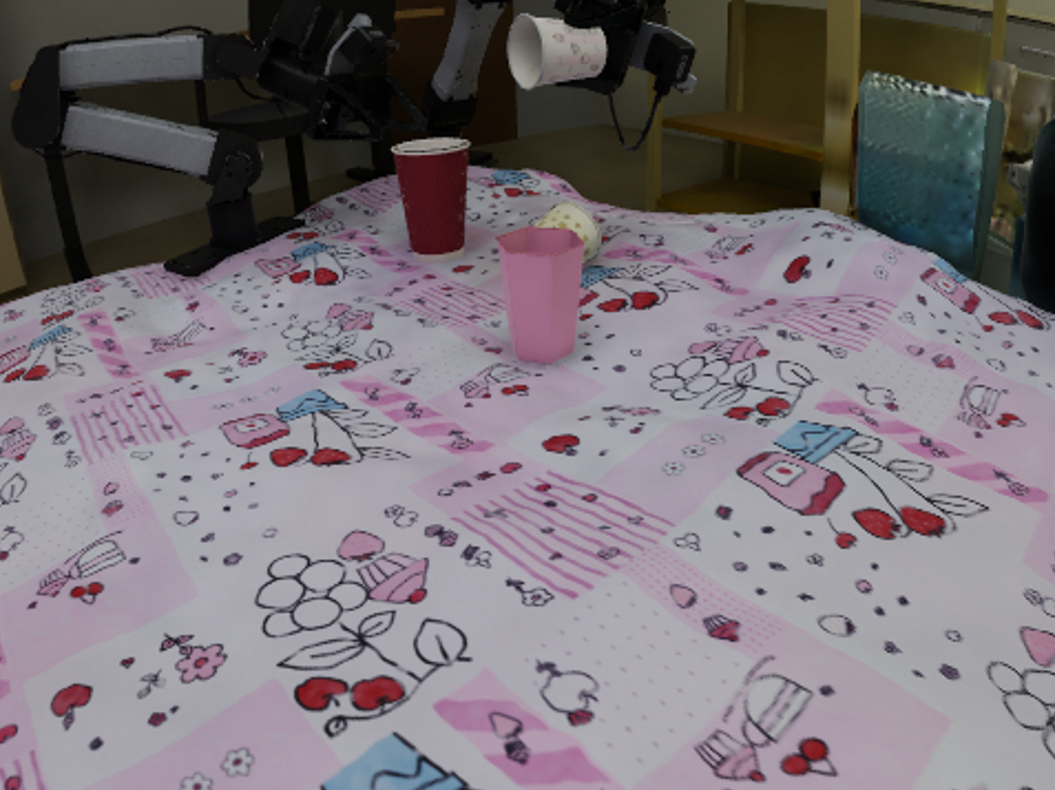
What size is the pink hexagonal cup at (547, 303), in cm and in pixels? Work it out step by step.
Real size ≈ 11.2 cm
Edge pixels: (537, 225), (556, 360)
Size in the image = √((556 − 537)² + (360 − 225)²) = 136 px
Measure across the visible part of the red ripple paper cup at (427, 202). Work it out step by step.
Real size ≈ 7.1 cm
Edge pixels: (403, 204), (466, 200)
Size in the image = √((466 − 403)² + (204 − 200)²) = 63 px
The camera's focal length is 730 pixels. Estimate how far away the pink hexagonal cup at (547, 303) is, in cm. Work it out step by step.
Distance = focal length × real size ÷ size in the image = 730 × 11.2 ÷ 136 = 60.1 cm
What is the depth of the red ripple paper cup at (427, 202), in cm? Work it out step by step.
Distance = focal length × real size ÷ size in the image = 730 × 7.1 ÷ 63 = 82.3 cm
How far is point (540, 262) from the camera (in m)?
0.54
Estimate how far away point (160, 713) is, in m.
0.28
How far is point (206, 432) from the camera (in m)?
0.50
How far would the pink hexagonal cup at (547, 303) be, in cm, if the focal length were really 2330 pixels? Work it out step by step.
Distance = focal length × real size ÷ size in the image = 2330 × 11.2 ÷ 136 = 191.9 cm
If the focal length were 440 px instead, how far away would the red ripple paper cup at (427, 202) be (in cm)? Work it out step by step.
Distance = focal length × real size ÷ size in the image = 440 × 7.1 ÷ 63 = 49.6 cm
